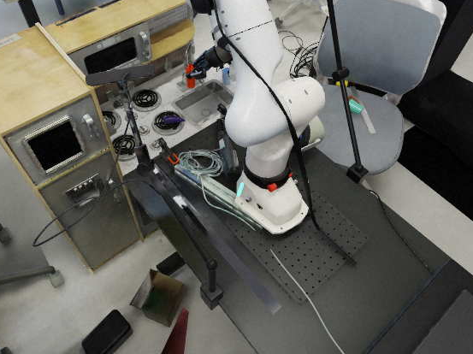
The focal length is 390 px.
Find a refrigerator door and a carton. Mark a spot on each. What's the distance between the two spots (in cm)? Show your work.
Refrigerator door: pixel (62, 150), depth ≈ 116.8 cm
Carton: pixel (156, 304), depth ≈ 155.8 cm
Gap in the image plane ≈ 66.2 cm
Depth gap = 155.8 − 116.8 = 39.0 cm
Distance = √(gap in the image plane² + depth gap²) = √(66.2² + 39.0²) = 76.8 cm
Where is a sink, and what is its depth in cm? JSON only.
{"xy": [192, 104], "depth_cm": 175.0}
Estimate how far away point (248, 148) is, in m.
1.00
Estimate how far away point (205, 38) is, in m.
2.87
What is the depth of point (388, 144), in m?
1.65
